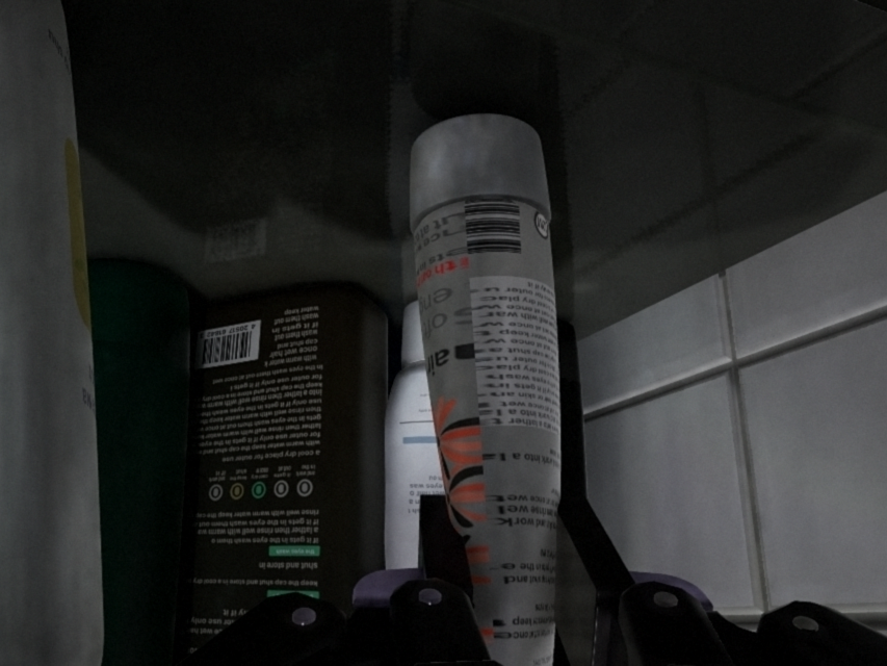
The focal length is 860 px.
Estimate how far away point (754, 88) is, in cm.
18.1
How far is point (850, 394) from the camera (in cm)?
22.3
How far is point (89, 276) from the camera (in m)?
0.261
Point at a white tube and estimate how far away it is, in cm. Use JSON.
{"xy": [469, 357], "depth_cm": 16.1}
